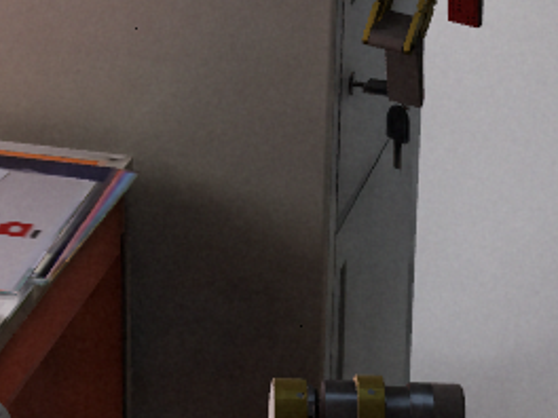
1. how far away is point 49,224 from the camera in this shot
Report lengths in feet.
9.2 ft
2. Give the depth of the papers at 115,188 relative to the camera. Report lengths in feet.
9.4 ft
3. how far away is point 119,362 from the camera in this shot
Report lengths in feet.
9.7 ft
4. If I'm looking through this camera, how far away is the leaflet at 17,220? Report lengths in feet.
9.2 ft
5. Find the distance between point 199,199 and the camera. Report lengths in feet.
9.7 ft
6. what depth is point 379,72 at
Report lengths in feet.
10.1 ft
